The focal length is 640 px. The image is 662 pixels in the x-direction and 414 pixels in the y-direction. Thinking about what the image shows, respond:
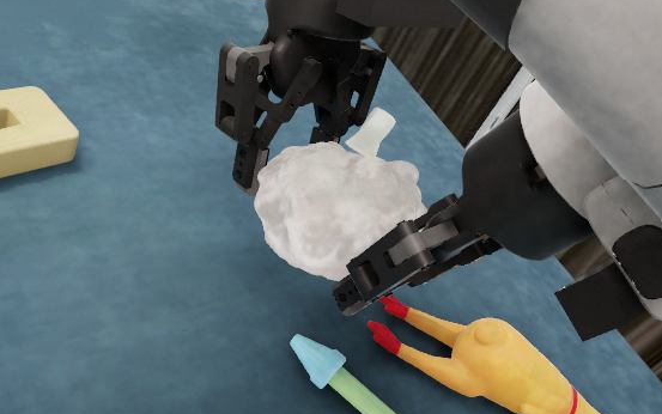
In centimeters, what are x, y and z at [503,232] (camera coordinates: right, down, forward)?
(8.7, 1.3, 32.0)

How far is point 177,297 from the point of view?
1.680ft

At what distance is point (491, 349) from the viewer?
1.749 feet

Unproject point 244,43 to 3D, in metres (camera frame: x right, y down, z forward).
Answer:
(-0.115, -0.217, 0.860)

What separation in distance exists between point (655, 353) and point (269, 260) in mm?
544

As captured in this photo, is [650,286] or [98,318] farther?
[98,318]

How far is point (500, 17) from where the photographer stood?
17.9cm

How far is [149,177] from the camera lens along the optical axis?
1.960ft

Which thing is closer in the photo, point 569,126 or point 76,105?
point 569,126

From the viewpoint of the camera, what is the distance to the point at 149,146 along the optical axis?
2.063 feet

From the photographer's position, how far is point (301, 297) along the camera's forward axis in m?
0.568

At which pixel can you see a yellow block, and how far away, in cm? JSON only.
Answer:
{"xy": [22, 144], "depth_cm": 52.0}

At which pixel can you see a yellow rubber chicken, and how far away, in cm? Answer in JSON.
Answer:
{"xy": [489, 351], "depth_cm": 53.3}

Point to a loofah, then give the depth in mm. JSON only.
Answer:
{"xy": [325, 218], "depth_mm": 390}

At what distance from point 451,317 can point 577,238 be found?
0.331m

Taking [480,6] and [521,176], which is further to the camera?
[521,176]

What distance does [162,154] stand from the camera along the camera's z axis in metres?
0.628

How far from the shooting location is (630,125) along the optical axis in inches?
6.83

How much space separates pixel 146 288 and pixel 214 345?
7.0 centimetres
